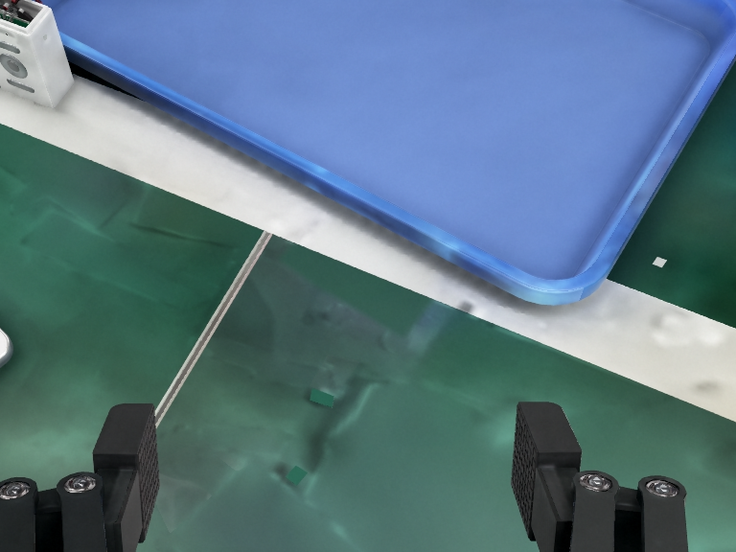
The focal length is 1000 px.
If I'm looking through this camera, how far away is point <514, 153>?
0.548 metres.

I'm wondering how far point <145, 7> is from point <287, 105>.
0.117 metres.

Which object lies further away from the lens, point <545, 479> or point <534, 343>?
Point <534, 343>.

In this picture, how far from the camera is point <287, 105>?
0.558 metres.

